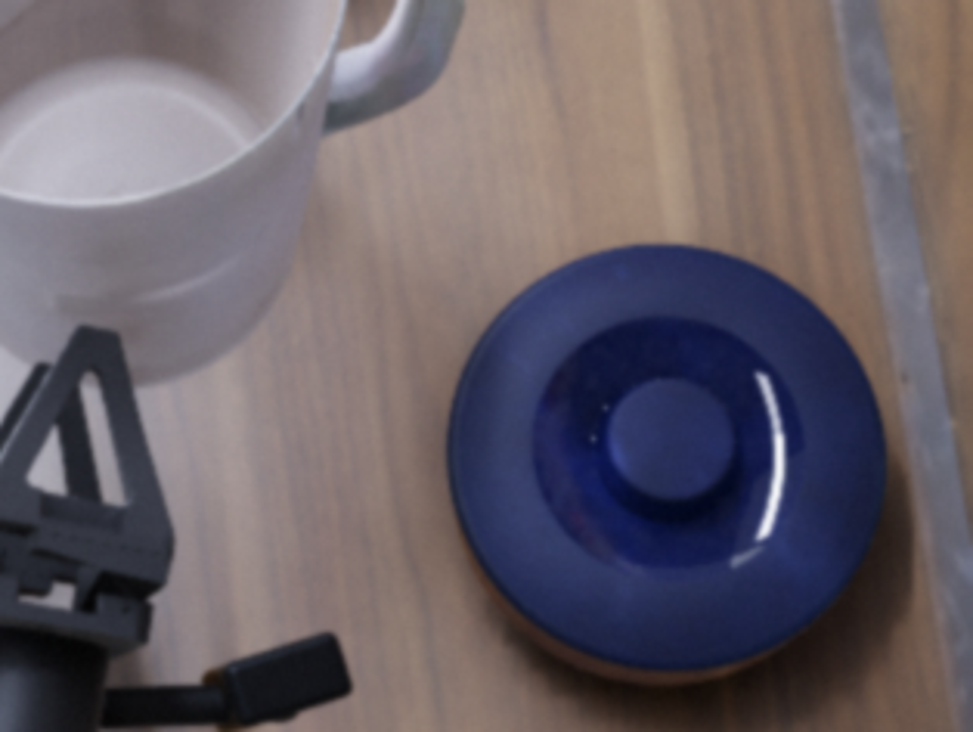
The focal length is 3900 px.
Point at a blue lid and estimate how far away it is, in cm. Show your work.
Location: (711, 460)
Edges: (666, 245), (666, 685)
Size in pixels = 685 - 245 = 440 px
Actual size ≈ 16.1 cm
Depth = focal length * actual size / size in pixels = 3900 * 16.1 / 440 = 142.7 cm
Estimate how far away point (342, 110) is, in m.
1.382
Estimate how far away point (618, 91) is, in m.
1.498
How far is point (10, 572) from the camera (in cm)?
136.6
